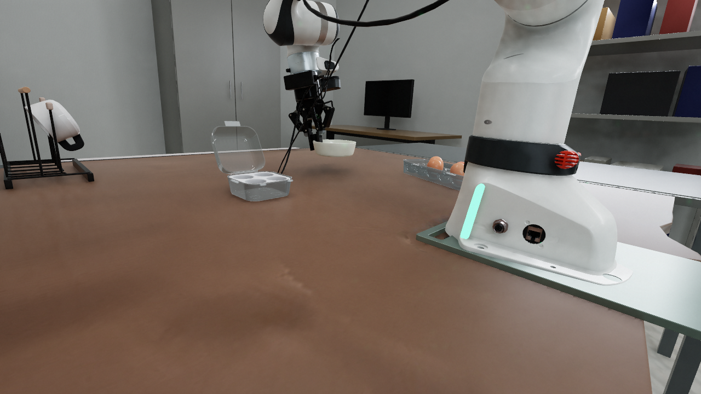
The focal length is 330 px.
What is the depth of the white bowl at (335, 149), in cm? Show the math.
True size ≈ 10.9 cm
Edge pixels: (314, 148), (354, 148)
Size in pixels = 354 - 314 = 40 px
Depth = focal length * true size / size in pixels = 330 * 10.9 / 40 = 89.9 cm
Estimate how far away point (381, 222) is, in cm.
51.3
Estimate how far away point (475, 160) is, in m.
0.423
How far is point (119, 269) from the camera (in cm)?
33.3
